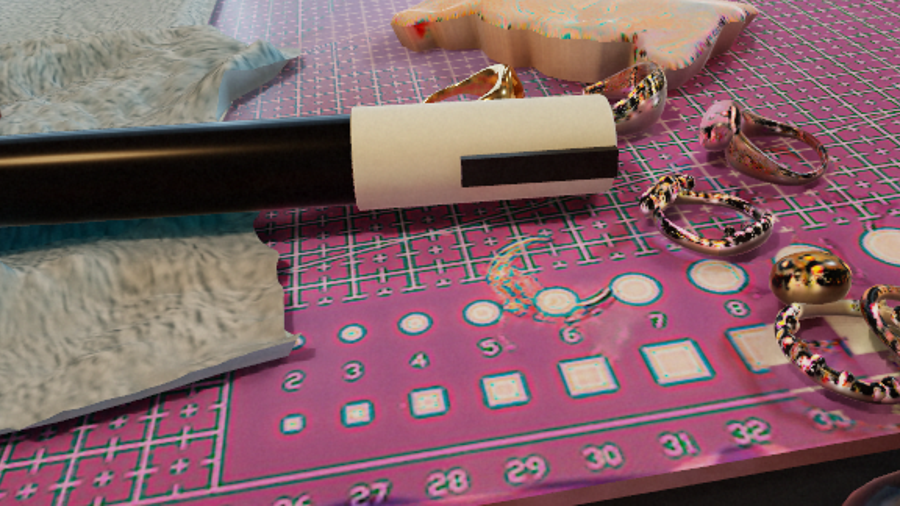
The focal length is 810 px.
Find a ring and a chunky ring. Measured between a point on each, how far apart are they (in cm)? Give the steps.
Ring: at (675, 194), depth ≈ 14.5 cm
Chunky ring: at (633, 80), depth ≈ 18.2 cm
Offset across the image ≈ 2.6 cm
Depth offset = 18.2 - 14.5 = 3.7 cm
Straight-line distance = √(offset across the image² + depth offset²) = √(2.6² + 3.7²) = 4.5 cm
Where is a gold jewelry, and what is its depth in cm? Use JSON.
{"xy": [797, 277], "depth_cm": 11.6}
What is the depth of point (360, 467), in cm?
10.6
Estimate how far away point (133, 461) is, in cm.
11.0
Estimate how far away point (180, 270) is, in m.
0.140
